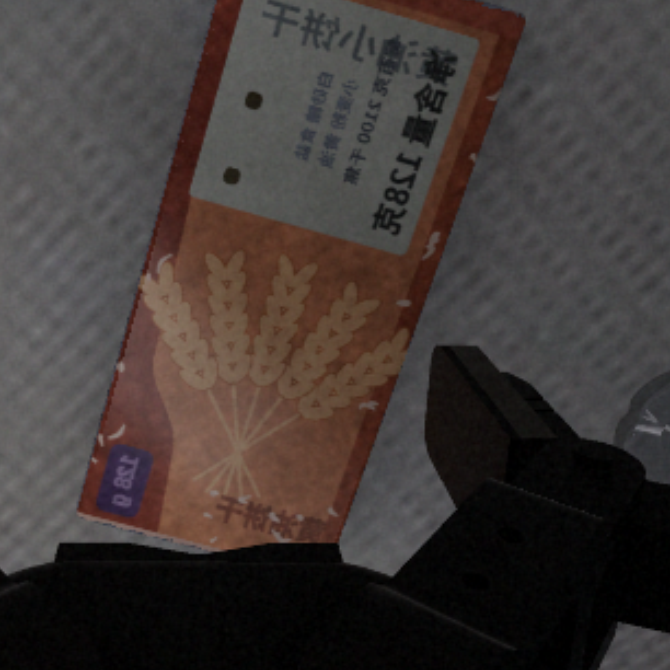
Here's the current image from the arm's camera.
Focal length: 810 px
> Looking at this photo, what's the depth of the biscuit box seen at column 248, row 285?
That's 260 millimeters.
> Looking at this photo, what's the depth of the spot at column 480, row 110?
That's 255 millimeters.
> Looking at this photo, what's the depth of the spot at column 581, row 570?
That's 87 millimeters.
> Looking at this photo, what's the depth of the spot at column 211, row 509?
That's 282 millimeters.
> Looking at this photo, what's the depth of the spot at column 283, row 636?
That's 78 millimeters.
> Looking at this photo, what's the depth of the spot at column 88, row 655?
That's 61 millimeters.
